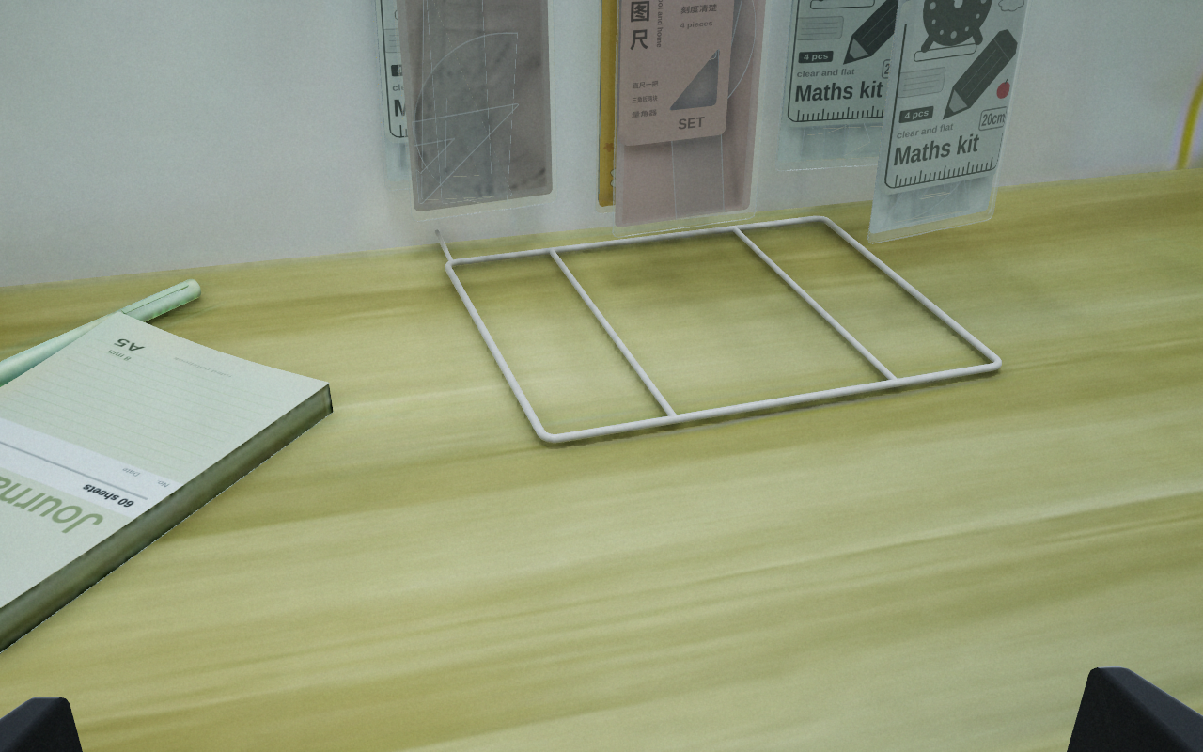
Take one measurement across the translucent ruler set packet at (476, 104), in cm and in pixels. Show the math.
Physical span ~ 8.4 cm
Edges: (402, 111), (556, 98)
Span in the image = sqrt((556 - 402)**2 + (111 - 98)**2) = 155 px
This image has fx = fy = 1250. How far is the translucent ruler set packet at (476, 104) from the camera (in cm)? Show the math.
Depth = focal length * physical span / span in the image = 1250 * 8.4 / 155 = 67.7 cm
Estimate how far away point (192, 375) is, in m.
0.613
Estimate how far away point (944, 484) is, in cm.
57.1
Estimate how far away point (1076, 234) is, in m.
0.823
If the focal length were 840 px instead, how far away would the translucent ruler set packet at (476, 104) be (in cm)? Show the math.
Depth = focal length * physical span / span in the image = 840 * 8.4 / 155 = 45.5 cm
